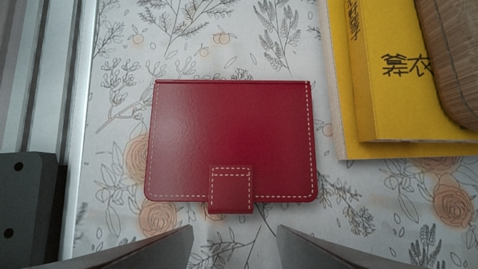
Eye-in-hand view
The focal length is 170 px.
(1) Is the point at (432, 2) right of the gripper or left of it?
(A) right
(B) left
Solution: (A) right
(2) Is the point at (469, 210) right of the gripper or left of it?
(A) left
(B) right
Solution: (B) right
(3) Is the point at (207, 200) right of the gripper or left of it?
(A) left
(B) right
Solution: (A) left
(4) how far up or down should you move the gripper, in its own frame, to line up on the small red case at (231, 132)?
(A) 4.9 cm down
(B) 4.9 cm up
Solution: (B) 4.9 cm up
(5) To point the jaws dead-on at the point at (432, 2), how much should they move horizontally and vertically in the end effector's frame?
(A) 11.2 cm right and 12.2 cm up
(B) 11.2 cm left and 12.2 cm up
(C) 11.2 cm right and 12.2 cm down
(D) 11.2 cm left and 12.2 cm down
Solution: (A) 11.2 cm right and 12.2 cm up
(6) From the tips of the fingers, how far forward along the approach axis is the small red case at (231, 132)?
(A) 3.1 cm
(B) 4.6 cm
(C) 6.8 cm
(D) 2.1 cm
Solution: (A) 3.1 cm
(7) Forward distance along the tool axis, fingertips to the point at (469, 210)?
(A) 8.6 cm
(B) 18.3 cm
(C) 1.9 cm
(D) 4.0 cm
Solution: (C) 1.9 cm
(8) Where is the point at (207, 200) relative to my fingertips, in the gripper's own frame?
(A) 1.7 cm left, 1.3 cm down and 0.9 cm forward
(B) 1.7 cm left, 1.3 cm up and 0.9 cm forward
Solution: (B) 1.7 cm left, 1.3 cm up and 0.9 cm forward
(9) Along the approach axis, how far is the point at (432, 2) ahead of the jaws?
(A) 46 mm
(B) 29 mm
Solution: (A) 46 mm
